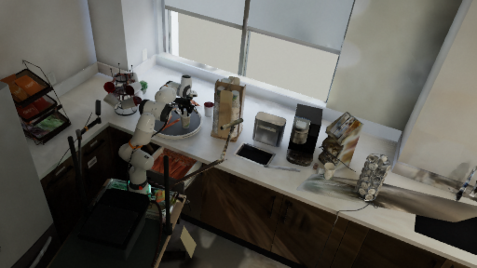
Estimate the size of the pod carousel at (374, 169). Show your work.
Actual size ~ 33.8 cm
Opposite edges: (363, 197), (381, 154)
Apparent size = sqrt((381 - 363)**2 + (197 - 154)**2) = 47 px
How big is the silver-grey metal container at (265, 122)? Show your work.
Actual size ~ 24.9 cm
Opposite edges: (264, 144), (272, 114)
Apparent size = sqrt((272 - 264)**2 + (144 - 114)**2) = 31 px
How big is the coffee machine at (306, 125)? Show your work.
Actual size ~ 36.0 cm
Opposite edges: (301, 151), (311, 106)
Apparent size = sqrt((311 - 301)**2 + (151 - 106)**2) = 46 px
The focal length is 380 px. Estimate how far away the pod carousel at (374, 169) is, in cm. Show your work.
Distance = focal length * actual size / apparent size = 380 * 33.8 / 47 = 273.3 cm
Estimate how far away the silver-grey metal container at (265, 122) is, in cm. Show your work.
Distance = focal length * actual size / apparent size = 380 * 24.9 / 31 = 305.2 cm
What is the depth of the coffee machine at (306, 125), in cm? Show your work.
Distance = focal length * actual size / apparent size = 380 * 36.0 / 46 = 297.4 cm
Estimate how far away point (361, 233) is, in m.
2.643
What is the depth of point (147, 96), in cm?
347.8
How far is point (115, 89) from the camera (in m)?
3.111
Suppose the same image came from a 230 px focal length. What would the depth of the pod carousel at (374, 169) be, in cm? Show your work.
Distance = focal length * actual size / apparent size = 230 * 33.8 / 47 = 165.4 cm
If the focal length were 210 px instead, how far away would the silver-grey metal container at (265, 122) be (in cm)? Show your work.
Distance = focal length * actual size / apparent size = 210 * 24.9 / 31 = 168.7 cm
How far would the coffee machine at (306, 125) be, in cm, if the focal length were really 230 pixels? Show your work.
Distance = focal length * actual size / apparent size = 230 * 36.0 / 46 = 180.0 cm
